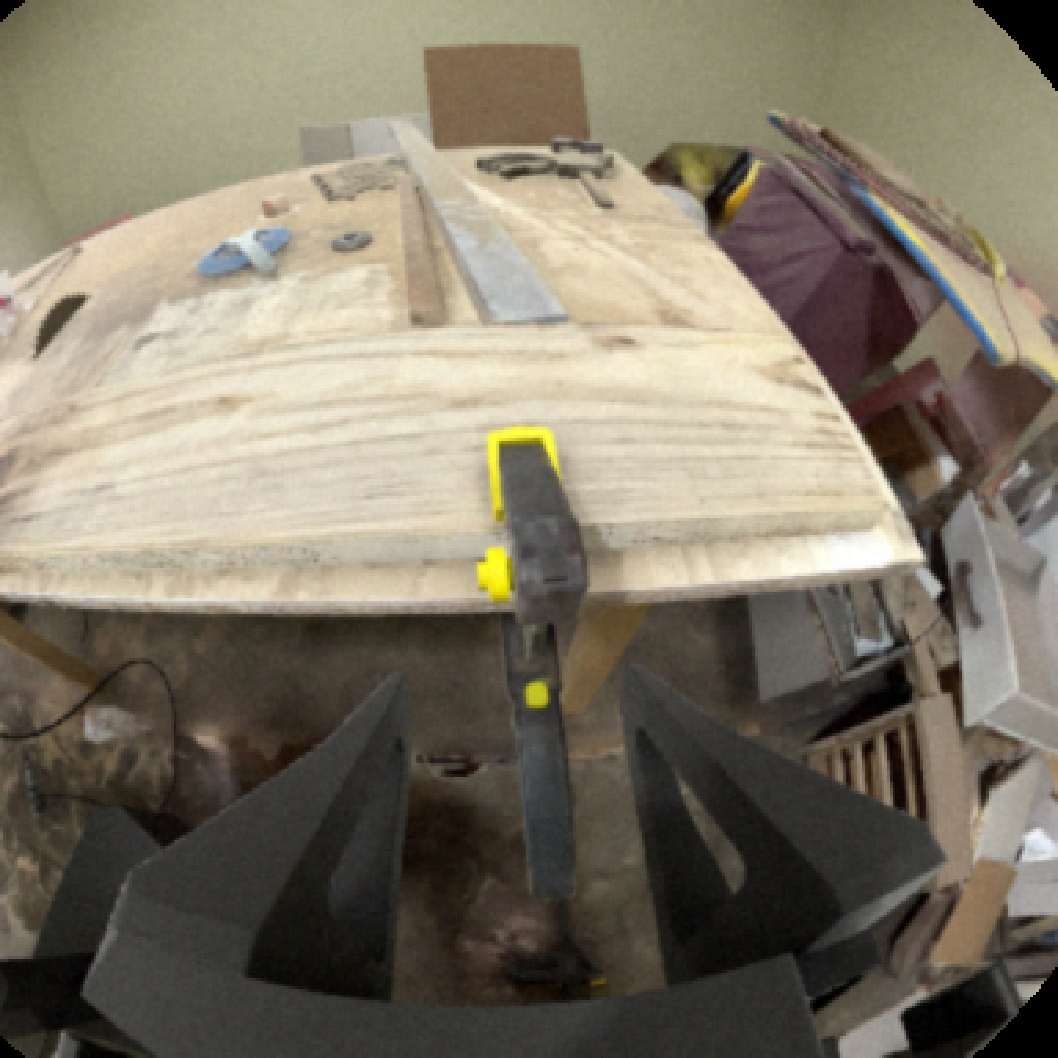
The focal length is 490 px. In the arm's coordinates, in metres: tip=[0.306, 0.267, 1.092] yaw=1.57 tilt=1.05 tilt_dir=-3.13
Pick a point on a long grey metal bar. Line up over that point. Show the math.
Long grey metal bar: pixel (524, 290)
Spot straight below the gripper: (507, 806)
Gap right in the image ≈ 0.020 m
Gap up in the image ≈ 0.258 m
Image right, in the arm's axes = (cos(yaw), sin(yaw)) = (cos(1.57), sin(1.57)) = (0.001, 1.000)
Image up, in the arm's axes = (-sin(yaw), cos(yaw)) = (-1.000, 0.001)
Move = gap right × image right + gap up × image up = 0.020 × (0.001, 1.000) + 0.258 × (-1.000, 0.001) = (-0.258, 0.020) m
New position = tip + move = (0.306, 0.267) + (-0.258, 0.020) = (0.048, 0.287) m
Length of the move = √((-0.258)² + 0.020²) = 0.259 m
Lined up before the move (within 0.02 m)? 0.259 ≥ 0.02, so no
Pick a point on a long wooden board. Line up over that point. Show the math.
Long wooden board: pixel (155, 458)
Spot straight below the gripper: (507, 806)
Gap right in the image ≈ -0.184 m
Gap up in the image ≈ 0.127 m
Image right, in the arm's axes = (cos(yaw), sin(yaw)) = (cos(1.57), sin(1.57)) = (0.001, 1.000)
Image up, in the arm's axes = (-sin(yaw), cos(yaw)) = (-1.000, 0.001)
Move = gap right × image right + gap up × image up = -0.184 × (0.001, 1.000) + 0.127 × (-1.000, 0.001) = (-0.127, -0.184) m
New position = tip + move = (0.306, 0.267) + (-0.127, -0.184) = (0.179, 0.083) m
Length of the move = √((-0.127)² + (-0.184)²) = 0.224 m
Lined up before the move (within 0.02 m)? 0.224 ≥ 0.02, so no
